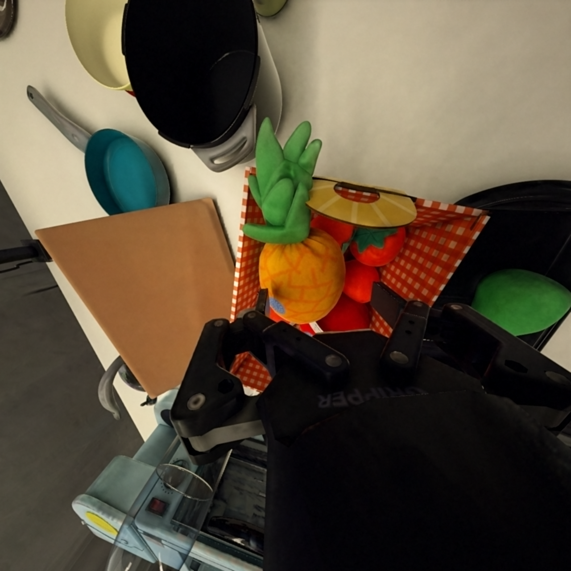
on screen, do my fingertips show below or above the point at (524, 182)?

below

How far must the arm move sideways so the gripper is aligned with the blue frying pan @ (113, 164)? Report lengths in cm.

left by 27.1 cm

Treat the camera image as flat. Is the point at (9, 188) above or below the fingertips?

above

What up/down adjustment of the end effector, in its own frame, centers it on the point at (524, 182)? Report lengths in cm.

up by 8.8 cm

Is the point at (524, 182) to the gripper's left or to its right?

right

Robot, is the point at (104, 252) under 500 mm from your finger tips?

yes

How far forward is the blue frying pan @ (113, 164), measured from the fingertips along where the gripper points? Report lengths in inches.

approx. 6.9 in

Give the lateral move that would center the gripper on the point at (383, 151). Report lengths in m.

right by 0.080 m

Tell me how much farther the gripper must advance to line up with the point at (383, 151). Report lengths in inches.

approx. 3.5 in

